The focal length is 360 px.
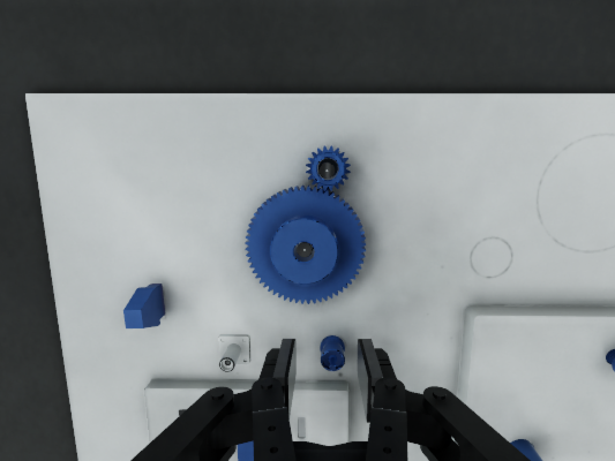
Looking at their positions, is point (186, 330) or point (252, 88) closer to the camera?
point (252, 88)

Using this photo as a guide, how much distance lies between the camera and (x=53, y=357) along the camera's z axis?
0.22m

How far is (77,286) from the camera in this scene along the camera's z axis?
20.8 centimetres

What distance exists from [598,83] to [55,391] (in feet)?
1.16

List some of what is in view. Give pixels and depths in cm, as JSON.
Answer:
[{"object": "small blue cylinder", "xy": [334, 355], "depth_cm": 19.2}, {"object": "large blue disc", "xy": [343, 227], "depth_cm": 18.3}, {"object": "small blue block", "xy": [147, 310], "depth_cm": 18.5}]

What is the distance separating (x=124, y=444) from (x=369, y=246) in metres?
0.19

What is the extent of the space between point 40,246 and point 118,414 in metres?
0.11

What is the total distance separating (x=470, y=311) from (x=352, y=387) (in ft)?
0.27

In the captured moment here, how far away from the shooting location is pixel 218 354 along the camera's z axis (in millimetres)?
211

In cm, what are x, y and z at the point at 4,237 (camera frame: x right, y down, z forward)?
(-17.1, 0.4, 21.1)

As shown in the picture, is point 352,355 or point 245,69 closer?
point 245,69

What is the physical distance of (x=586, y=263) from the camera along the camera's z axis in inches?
7.44

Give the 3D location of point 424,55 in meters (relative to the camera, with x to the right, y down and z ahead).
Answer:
(0.059, -0.089, 0.180)

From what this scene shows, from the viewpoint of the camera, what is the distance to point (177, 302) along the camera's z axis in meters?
0.21

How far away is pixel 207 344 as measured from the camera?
0.21m

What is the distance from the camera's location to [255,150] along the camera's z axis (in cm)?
18.8

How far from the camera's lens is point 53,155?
0.637ft
